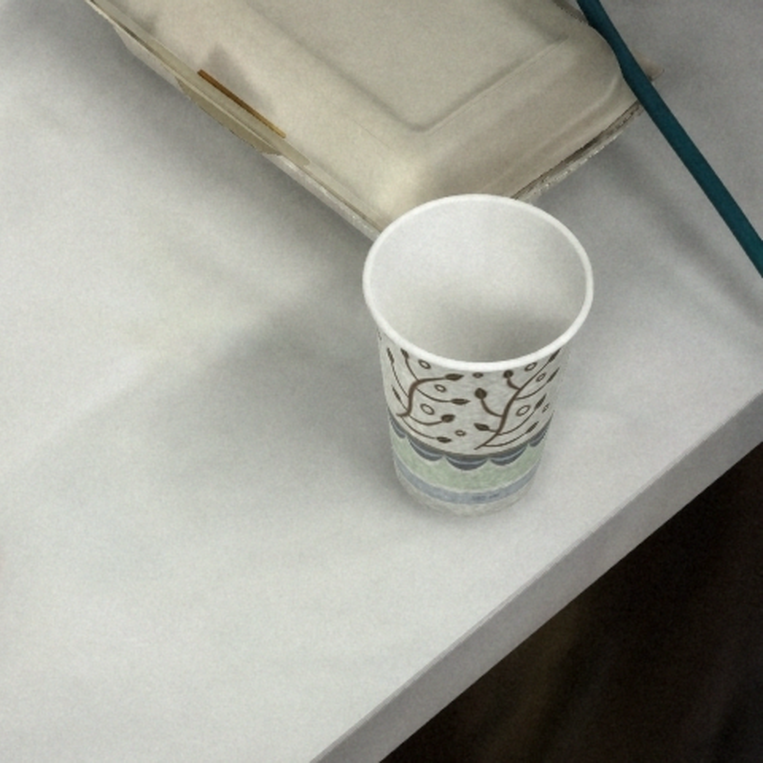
### Work out how far the paper cup at pixel <487, 272> is from the camera's viewpoint. A rough figure will do.
Maybe 159 centimetres.

### Tell me the actual length of the paper cup at pixel <487, 272>. A rough figure will do.
It measures roughly 13 centimetres.

